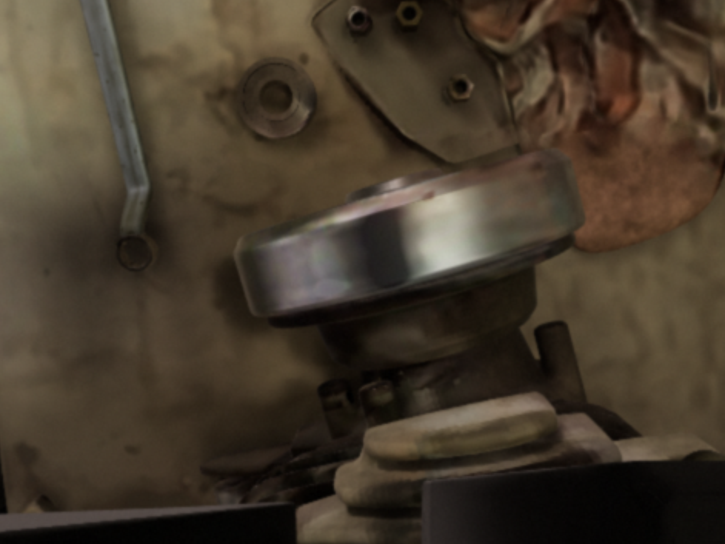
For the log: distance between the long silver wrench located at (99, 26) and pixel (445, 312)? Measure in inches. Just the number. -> 8.0
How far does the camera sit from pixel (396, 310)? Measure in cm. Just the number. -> 23.5
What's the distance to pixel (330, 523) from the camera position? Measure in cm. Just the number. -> 14.5
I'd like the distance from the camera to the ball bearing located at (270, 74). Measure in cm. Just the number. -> 32.7
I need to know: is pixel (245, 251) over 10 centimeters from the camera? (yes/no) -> Yes
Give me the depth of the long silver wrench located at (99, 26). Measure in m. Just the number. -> 0.323
